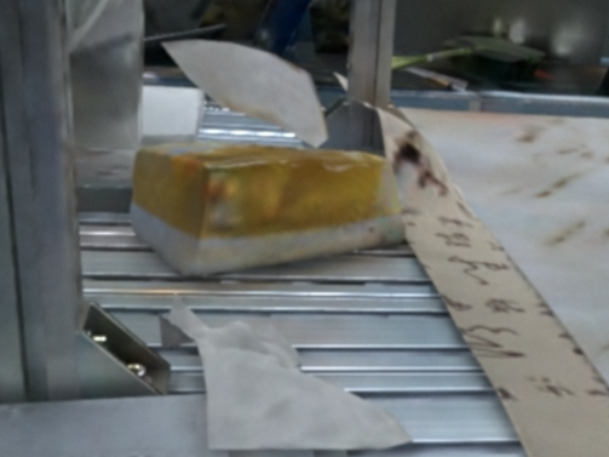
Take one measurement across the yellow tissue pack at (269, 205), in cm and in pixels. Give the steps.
Physical size ≈ 14.8 cm
Edge pixels: (130, 212), (399, 199)
Size in pixels = √((399 − 130)² + (212 − 199)²) = 269 px
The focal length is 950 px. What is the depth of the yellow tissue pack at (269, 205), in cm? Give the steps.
Distance = focal length × physical size / size in pixels = 950 × 14.8 / 269 = 52.3 cm
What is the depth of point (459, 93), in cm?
154.8
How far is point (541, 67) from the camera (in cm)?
193.3
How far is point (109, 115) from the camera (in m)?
0.61
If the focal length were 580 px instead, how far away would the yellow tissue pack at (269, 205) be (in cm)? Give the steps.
Distance = focal length × physical size / size in pixels = 580 × 14.8 / 269 = 31.9 cm
